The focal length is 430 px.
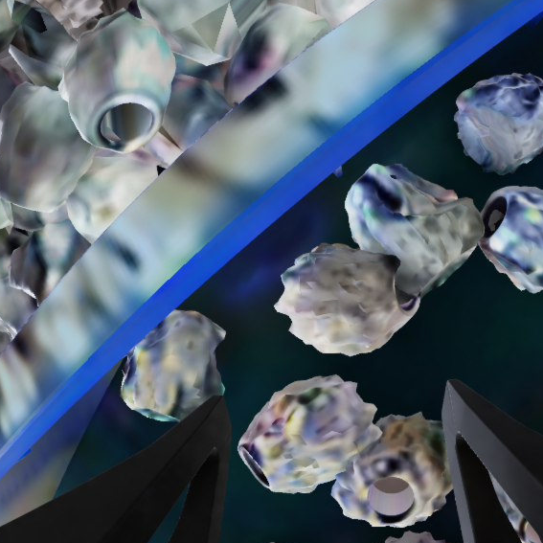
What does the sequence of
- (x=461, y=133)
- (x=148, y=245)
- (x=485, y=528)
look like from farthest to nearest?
(x=461, y=133), (x=148, y=245), (x=485, y=528)

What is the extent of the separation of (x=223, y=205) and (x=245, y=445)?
0.257ft

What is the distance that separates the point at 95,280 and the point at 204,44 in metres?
0.072

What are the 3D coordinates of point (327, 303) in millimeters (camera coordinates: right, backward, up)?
(17, -129, -10)

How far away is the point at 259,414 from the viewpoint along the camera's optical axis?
143 millimetres

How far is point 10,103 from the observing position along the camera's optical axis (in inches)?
4.51

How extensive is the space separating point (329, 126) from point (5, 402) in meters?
0.131

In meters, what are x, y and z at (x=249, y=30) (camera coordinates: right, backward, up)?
(-0.009, -0.122, 0.077)

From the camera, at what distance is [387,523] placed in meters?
0.114

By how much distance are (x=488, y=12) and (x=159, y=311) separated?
0.114 m

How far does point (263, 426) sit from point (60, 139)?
0.354 ft

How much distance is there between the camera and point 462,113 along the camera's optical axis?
132 millimetres

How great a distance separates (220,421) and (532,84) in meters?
0.145

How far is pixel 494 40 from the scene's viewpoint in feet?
0.299

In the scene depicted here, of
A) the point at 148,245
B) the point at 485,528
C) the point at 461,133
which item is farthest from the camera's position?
the point at 461,133

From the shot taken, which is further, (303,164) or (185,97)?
(185,97)

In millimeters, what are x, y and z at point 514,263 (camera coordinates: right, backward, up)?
(71, -112, 2)

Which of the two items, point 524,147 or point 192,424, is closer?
point 192,424

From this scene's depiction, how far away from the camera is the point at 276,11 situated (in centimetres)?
11.9

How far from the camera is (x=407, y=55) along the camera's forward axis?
0.087m

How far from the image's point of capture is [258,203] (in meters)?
0.097

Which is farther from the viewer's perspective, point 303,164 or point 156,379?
point 156,379

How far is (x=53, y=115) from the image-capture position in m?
0.112
